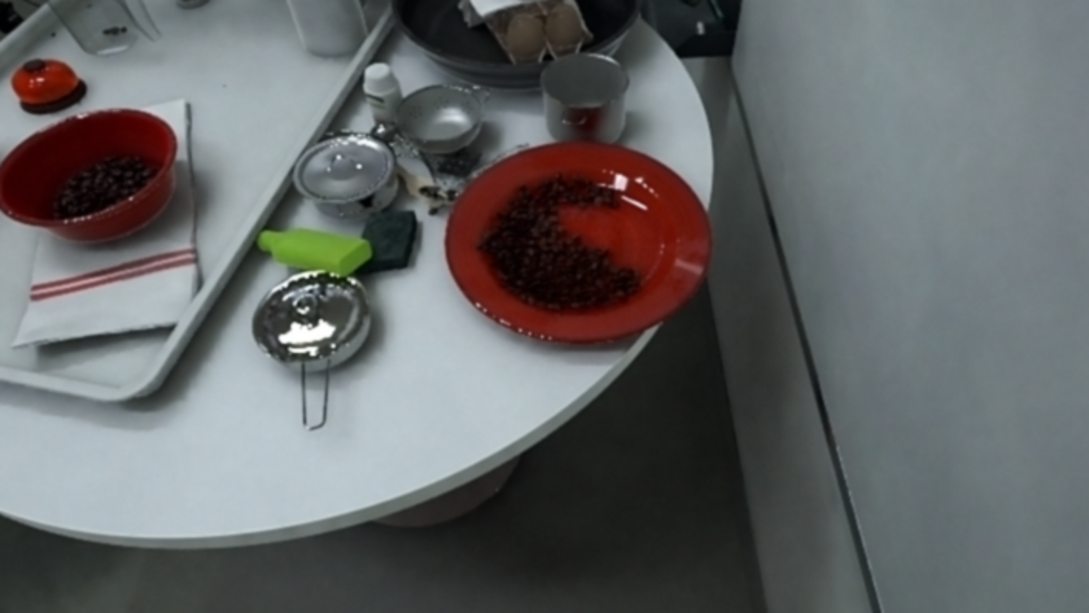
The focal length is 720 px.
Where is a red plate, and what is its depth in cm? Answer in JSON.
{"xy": [655, 194], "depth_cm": 73.8}
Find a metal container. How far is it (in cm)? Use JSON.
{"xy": [597, 99], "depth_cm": 83.9}
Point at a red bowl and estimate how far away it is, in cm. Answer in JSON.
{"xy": [101, 135], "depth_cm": 74.5}
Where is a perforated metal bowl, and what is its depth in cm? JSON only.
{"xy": [455, 113], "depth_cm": 81.8}
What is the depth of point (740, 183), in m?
1.168
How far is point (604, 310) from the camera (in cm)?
65.8
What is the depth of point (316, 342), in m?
0.605
